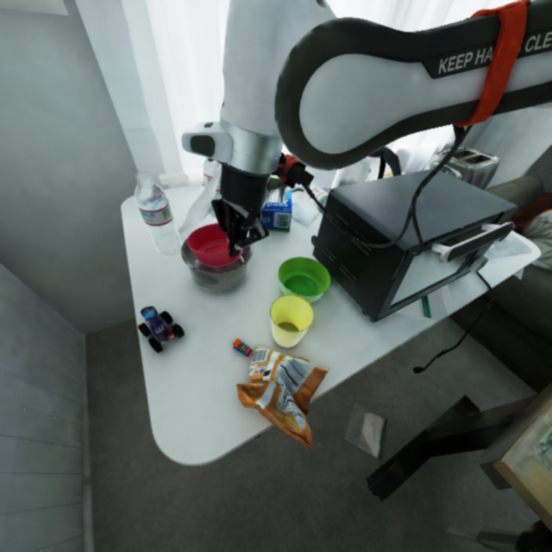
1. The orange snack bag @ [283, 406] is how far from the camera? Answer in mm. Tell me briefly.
It's about 321mm away.
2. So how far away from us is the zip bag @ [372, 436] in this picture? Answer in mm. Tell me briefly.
It's about 973mm away.
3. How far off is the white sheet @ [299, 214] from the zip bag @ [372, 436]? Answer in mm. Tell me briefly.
Roughly 1000mm in a straight line.
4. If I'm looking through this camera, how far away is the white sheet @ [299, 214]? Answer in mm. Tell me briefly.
Maybe 738mm.
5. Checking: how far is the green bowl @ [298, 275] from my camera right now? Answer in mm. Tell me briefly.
Estimated at 561mm.
